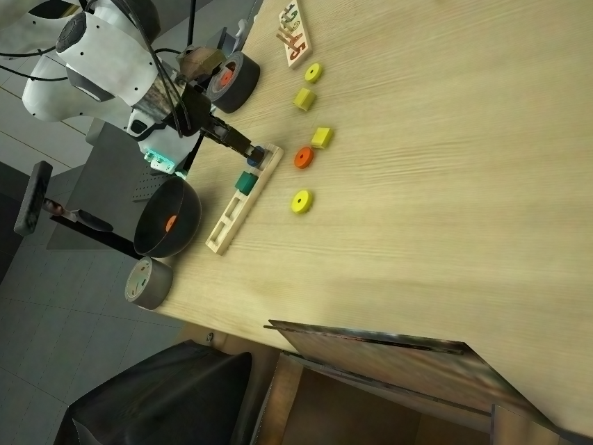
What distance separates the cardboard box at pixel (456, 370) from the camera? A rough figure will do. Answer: 50 cm
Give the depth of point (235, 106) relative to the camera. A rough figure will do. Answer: 123 cm
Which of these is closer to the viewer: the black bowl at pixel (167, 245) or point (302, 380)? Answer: point (302, 380)
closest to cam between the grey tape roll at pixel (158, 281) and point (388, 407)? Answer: point (388, 407)
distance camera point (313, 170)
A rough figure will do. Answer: 92 cm
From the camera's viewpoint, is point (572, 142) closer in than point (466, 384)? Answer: no
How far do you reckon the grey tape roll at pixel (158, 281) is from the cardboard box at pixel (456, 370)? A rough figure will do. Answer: 71 cm
